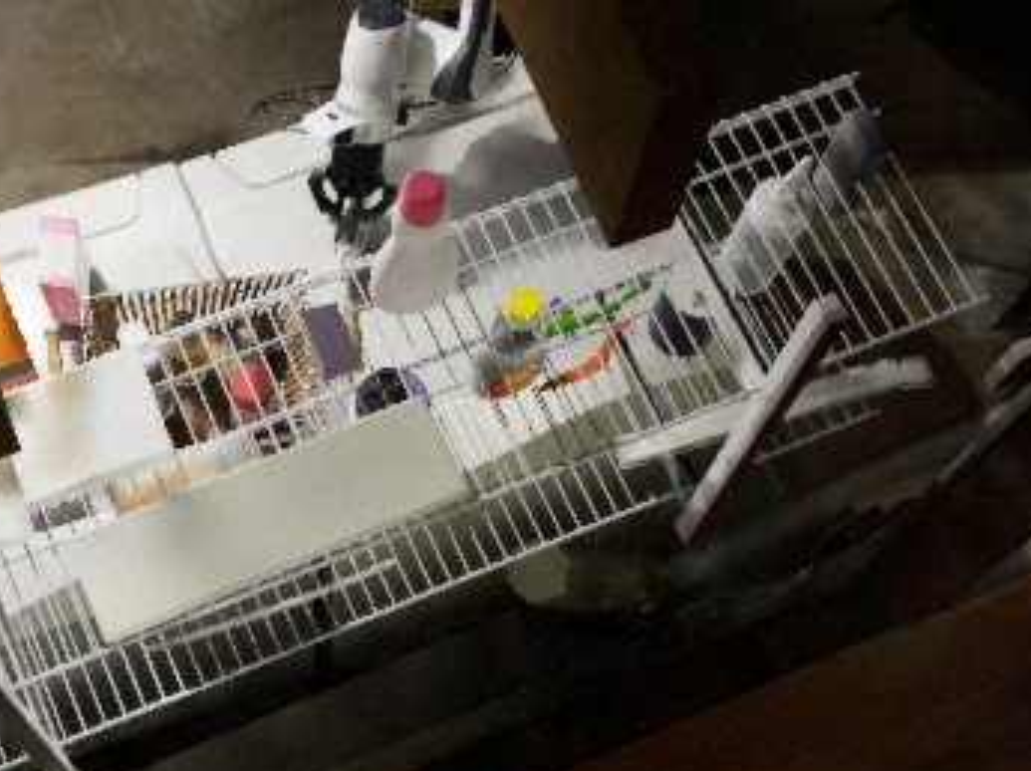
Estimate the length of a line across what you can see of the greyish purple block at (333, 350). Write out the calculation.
Real size ~ 7.6 cm
Opposite edges: (316, 307), (343, 374)
Size in pixels = sqrt((343 - 316)**2 + (374 - 307)**2) = 72 px
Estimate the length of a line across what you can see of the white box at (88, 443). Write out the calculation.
Real size ~ 12.8 cm
Opposite edges: (63, 370), (103, 486)
Size in pixels = sqrt((103 - 63)**2 + (486 - 370)**2) = 123 px
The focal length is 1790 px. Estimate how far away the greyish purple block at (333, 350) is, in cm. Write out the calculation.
Depth = focal length * real size / size in pixels = 1790 * 7.6 / 72 = 188.9 cm
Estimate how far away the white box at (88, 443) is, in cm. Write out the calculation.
Depth = focal length * real size / size in pixels = 1790 * 12.8 / 123 = 186.3 cm
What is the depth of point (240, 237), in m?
2.707
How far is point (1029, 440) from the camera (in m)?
2.564
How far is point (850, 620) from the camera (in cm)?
345.4
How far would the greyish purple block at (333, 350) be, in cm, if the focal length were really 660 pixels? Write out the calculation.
Depth = focal length * real size / size in pixels = 660 * 7.6 / 72 = 69.7 cm
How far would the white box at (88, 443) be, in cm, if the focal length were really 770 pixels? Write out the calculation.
Depth = focal length * real size / size in pixels = 770 * 12.8 / 123 = 80.1 cm
